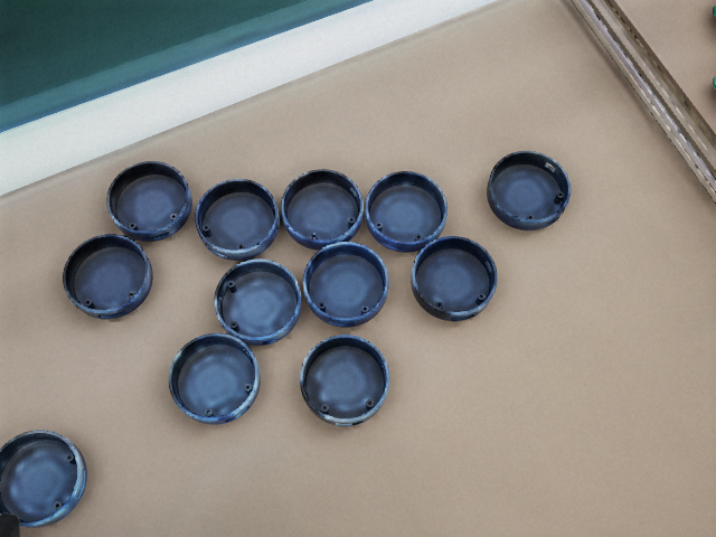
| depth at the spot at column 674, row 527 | 10 in |
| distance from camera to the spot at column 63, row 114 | 13 in |
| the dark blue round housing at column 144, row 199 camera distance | 12 in |
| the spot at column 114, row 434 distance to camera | 11 in |
